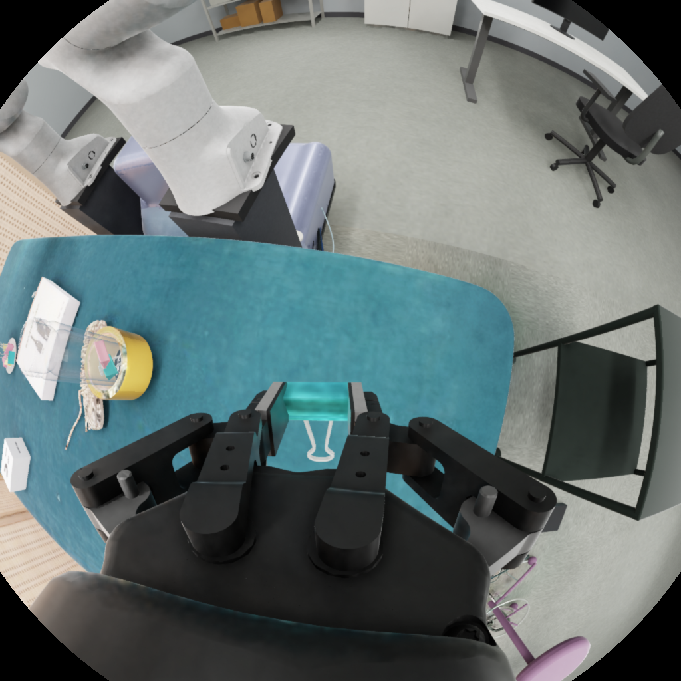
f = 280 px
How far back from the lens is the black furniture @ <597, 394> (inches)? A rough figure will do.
24 in
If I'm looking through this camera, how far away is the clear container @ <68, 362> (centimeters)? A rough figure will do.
20 cm
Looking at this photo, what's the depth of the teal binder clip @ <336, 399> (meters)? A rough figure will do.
0.13 m
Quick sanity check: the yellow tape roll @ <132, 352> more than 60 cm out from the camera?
no
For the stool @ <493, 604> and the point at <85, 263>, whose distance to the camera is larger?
the stool @ <493, 604>
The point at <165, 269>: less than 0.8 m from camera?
yes
